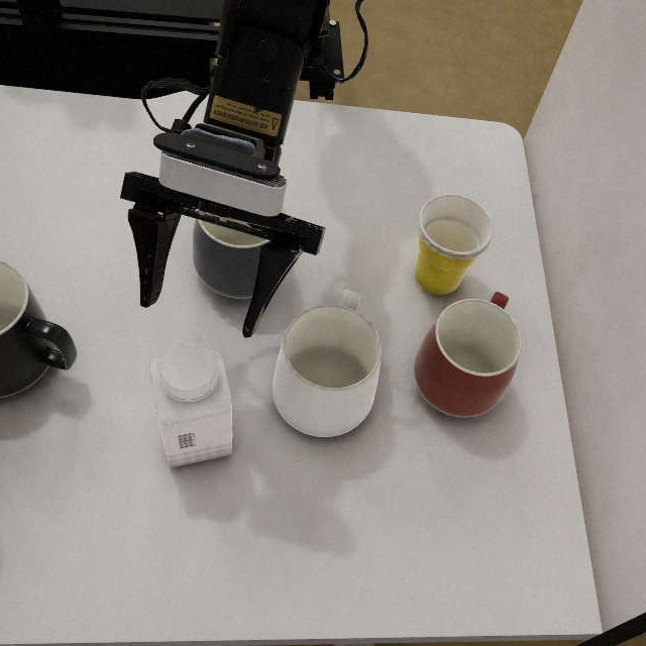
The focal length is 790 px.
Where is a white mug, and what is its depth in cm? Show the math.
Position in the image: (345, 381)
Edges: (314, 435), (343, 290)
Size in the image = √((343 − 314)² + (435 − 290)²) = 148 px
Actual size ≈ 13.1 cm
Depth = focal length × actual size ÷ size in the image = 790 × 13.1 ÷ 148 = 69.9 cm
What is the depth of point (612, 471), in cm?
68.3
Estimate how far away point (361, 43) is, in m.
2.13
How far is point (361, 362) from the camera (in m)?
0.74
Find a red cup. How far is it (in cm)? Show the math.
Position in the image: (469, 377)
Edges: (441, 411), (500, 292)
Size in the image = √((500 − 441)² + (411 − 292)²) = 133 px
Actual size ≈ 12.5 cm
Depth = focal length × actual size ÷ size in the image = 790 × 12.5 ÷ 133 = 74.2 cm
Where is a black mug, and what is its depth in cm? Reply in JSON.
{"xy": [6, 340], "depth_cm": 62.2}
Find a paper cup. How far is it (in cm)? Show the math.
Position in the image: (459, 228)
Edges: (420, 225), (492, 225)
Size in the image = 492 − 420 = 72 px
Actual size ≈ 7.3 cm
Depth = focal length × actual size ÷ size in the image = 790 × 7.3 ÷ 72 = 80.1 cm
